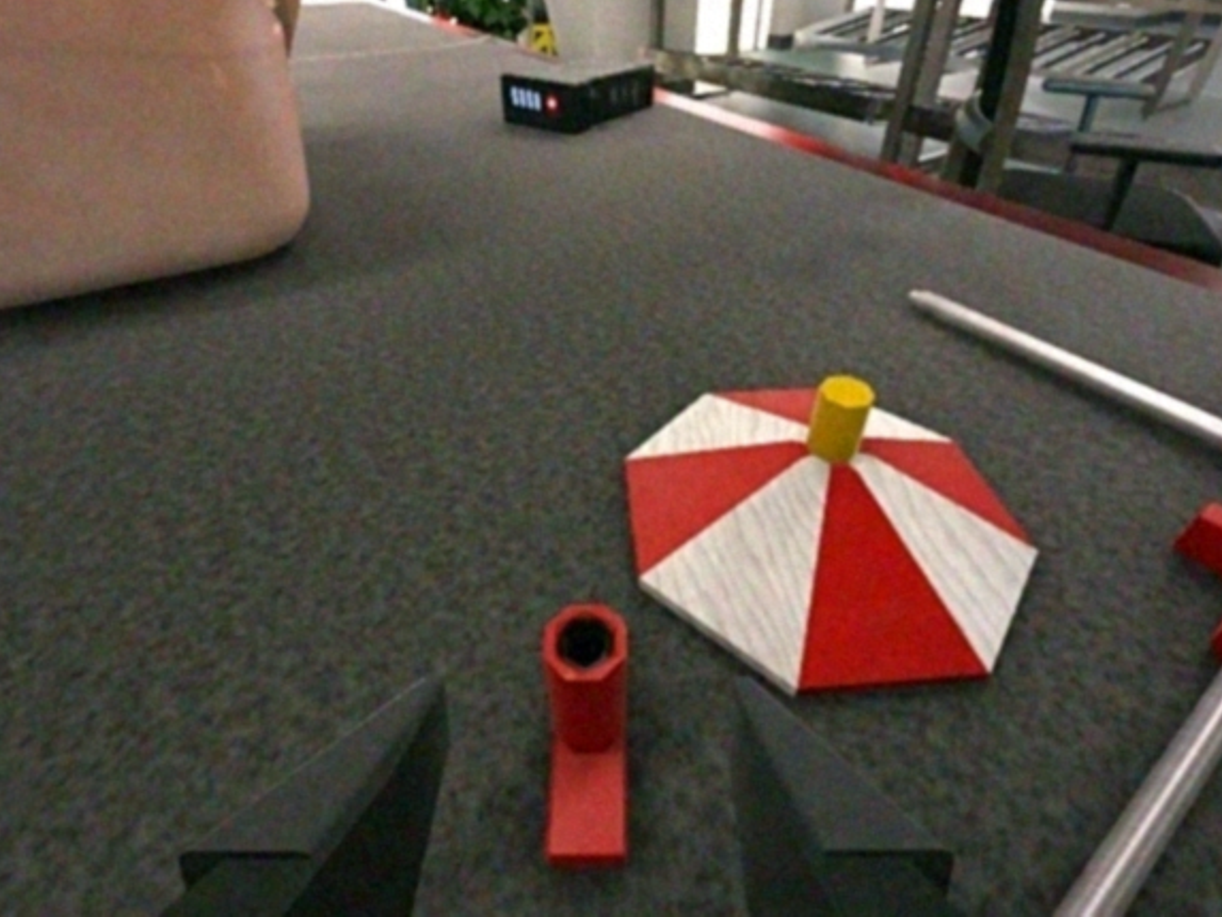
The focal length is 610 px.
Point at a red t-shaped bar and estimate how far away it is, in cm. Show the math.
Pixel: (583, 830)
Endpoints: (585, 606), (585, 870)
Apparent size = 870 − 606 = 264 px
Physical size ≈ 4.8 cm
Distance = focal length × physical size ÷ apparent size = 610 × 4.8 ÷ 264 = 11.1 cm
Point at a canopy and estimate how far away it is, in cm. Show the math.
Pixel: (839, 493)
Endpoints: (669, 423), (995, 656)
Apparent size = √((995 − 669)² + (656 − 423)²) = 401 px
Physical size ≈ 10.9 cm
Distance = focal length × physical size ÷ apparent size = 610 × 10.9 ÷ 401 = 16.6 cm
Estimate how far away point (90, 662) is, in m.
0.149
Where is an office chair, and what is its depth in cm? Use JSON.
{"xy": [990, 141], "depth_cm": 128.9}
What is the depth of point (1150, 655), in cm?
15.1
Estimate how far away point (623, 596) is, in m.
0.164
